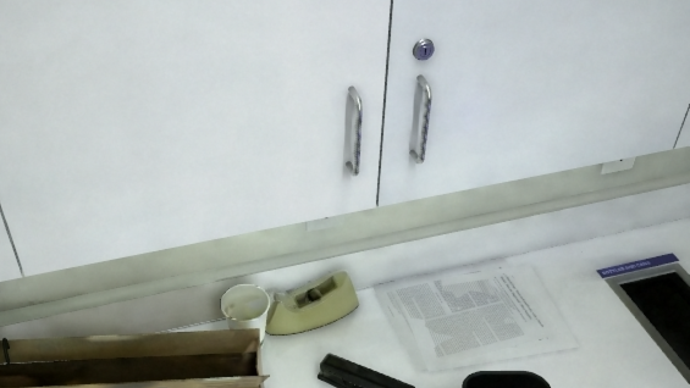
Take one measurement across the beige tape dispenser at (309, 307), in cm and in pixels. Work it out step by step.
Physical size ≈ 8.0 cm
Endpoints: (302, 286), (316, 328)
Size in the image = √((316 − 302)² + (328 − 286)²) = 44 px
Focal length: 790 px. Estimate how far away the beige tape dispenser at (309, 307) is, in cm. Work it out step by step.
Depth = focal length × physical size / size in the image = 790 × 8.0 / 44 = 143.6 cm
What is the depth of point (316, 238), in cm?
145.3
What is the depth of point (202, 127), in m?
0.842
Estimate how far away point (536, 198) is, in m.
1.551
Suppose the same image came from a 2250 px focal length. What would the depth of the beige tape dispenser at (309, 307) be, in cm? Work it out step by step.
Depth = focal length × physical size / size in the image = 2250 × 8.0 / 44 = 409.1 cm
